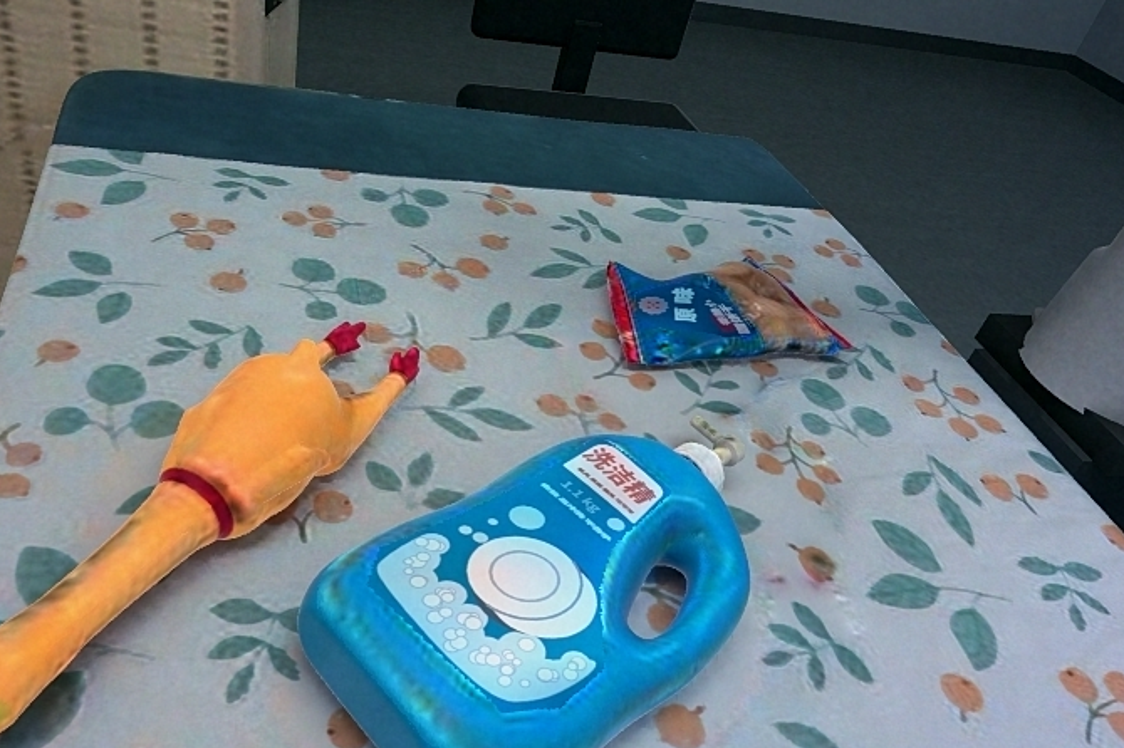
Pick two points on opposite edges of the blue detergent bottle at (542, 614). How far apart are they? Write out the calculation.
Physical size ≈ 12.8 cm
Opposite edges: (456, 503), (629, 725)
Apparent size = sqrt((629 - 456)^2 + (725 - 503)^2) = 281 px
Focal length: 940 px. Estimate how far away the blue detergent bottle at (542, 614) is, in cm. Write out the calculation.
Depth = focal length * physical size / apparent size = 940 * 12.8 / 281 = 42.8 cm
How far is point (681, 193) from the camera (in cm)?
92.5
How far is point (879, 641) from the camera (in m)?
0.522
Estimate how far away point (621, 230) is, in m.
0.837
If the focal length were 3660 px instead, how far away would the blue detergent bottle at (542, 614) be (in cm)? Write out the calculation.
Depth = focal length * physical size / apparent size = 3660 * 12.8 / 281 = 166.7 cm
